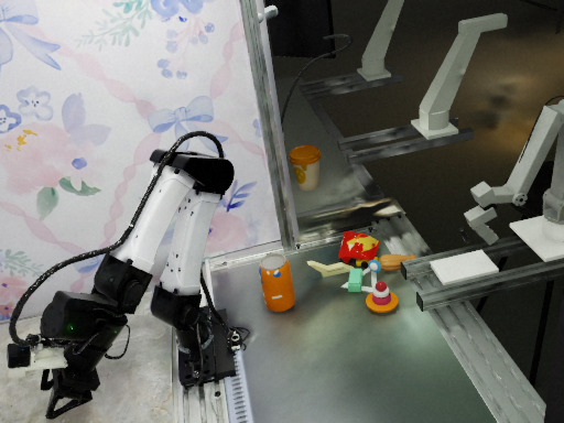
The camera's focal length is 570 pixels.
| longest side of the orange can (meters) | 0.122 |
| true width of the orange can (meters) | 0.062 |
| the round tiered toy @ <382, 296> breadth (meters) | 0.055 |
